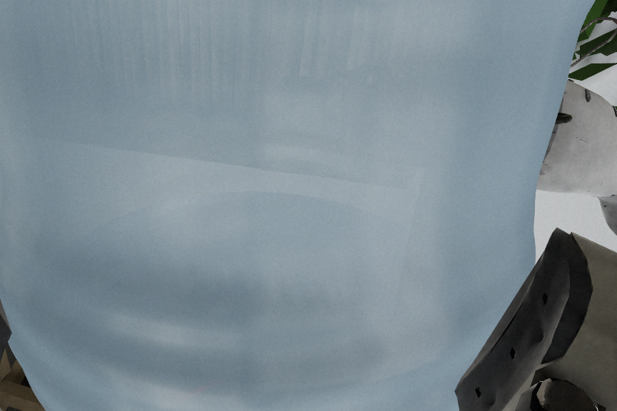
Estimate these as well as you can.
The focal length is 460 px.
(1) If the hand keeps moving straight where it points, how far until the fingertips are level with the spot at (571,102), in centimetres? Number only.
Solution: 31.4
(2) How far does the spot at (550,185) lie from the point of view of this shot, in centimetres? Number only.
Solution: 45.9
(3) If I wanted my jaws lined up with the spot at (550,185), how far would I slide sideways, in centimetres? Number only. Positive means right.
Solution: 29.0
